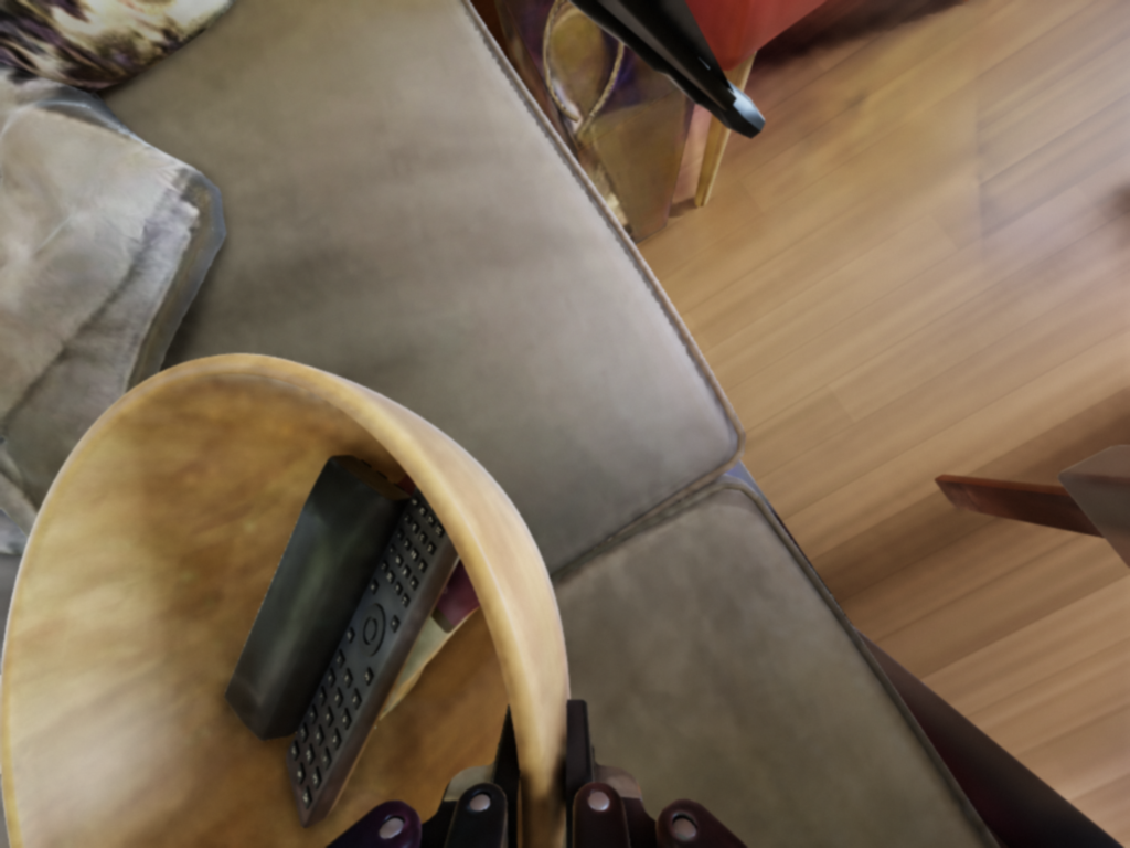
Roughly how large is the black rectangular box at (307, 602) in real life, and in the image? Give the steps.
Actual size ≈ 16.1 cm
Endpoints: (247, 728), (372, 469)
Size in pixels = sqrt((372 - 247)^2 + (728 - 469)^2) = 288 px
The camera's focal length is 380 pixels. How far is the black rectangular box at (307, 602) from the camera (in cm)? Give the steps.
Distance from the camera = focal length * actual size / size in pixels = 380 * 16.1 / 288 = 21.2 cm
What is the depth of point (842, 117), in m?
0.700
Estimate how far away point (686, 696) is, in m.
0.252
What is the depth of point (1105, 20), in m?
0.650
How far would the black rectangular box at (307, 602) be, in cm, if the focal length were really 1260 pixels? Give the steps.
Distance from the camera = focal length * actual size / size in pixels = 1260 * 16.1 / 288 = 70.4 cm
